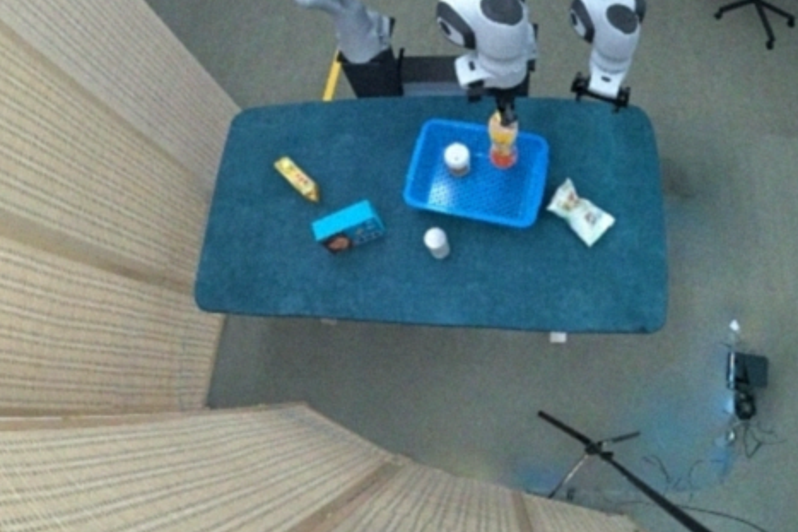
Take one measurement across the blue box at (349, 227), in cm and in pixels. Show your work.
Physical size ≈ 17.7 cm
Edges: (316, 241), (378, 215)
Size in the image = √((378 − 316)² + (241 − 215)²) = 67 px
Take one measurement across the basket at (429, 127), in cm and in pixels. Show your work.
Physical size ≈ 36.0 cm
Edges: (411, 158), (544, 184)
Size in the image = √((544 − 411)² + (184 − 158)²) = 136 px
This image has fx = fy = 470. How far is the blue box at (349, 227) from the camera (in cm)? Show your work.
Distance from the camera = focal length × physical size / size in the image = 470 × 17.7 / 67 = 124.2 cm
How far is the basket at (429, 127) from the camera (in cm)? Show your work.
Distance from the camera = focal length × physical size / size in the image = 470 × 36.0 / 136 = 124.4 cm
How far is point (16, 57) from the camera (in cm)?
89.8
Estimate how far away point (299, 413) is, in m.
1.78
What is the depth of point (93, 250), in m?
1.25
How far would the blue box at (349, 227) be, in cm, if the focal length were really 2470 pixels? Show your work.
Distance from the camera = focal length × physical size / size in the image = 2470 × 17.7 / 67 = 652.5 cm
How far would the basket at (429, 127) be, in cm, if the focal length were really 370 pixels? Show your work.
Distance from the camera = focal length × physical size / size in the image = 370 × 36.0 / 136 = 97.9 cm
